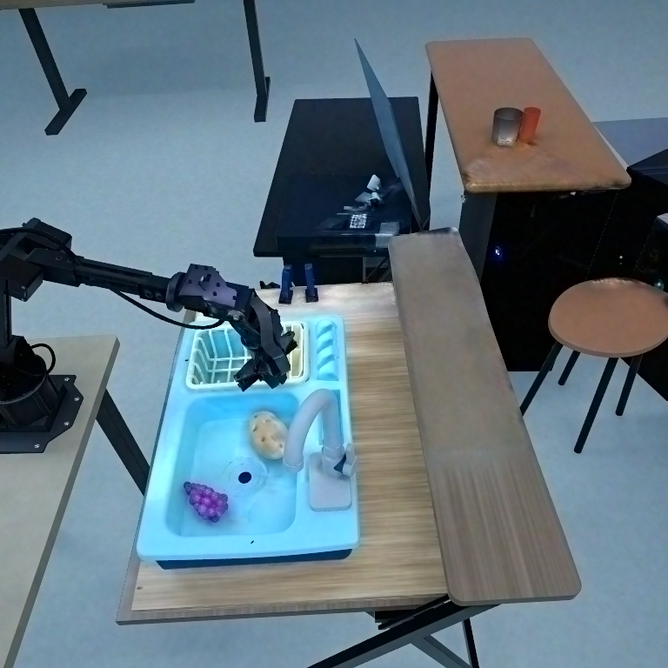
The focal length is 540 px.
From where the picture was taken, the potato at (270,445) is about 74 cm away.
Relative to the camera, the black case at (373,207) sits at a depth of 133 cm.
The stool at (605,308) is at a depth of 141 cm.
